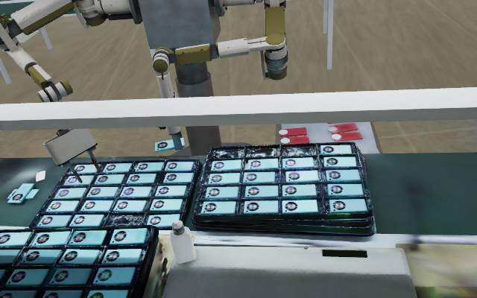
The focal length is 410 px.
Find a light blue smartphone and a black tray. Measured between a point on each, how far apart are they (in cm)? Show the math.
Light blue smartphone: at (168, 144), depth ≈ 147.8 cm
Black tray: at (186, 203), depth ≈ 140.9 cm
Difference across the image ≈ 21.7 cm
Depth difference = 147.8 - 140.9 = 6.9 cm
Straight-line distance = √(difference across the image² + depth difference²) = √(21.7² + 6.9²) = 22.8 cm
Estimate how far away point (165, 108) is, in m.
0.969
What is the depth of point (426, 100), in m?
0.873
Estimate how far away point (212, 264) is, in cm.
114.4
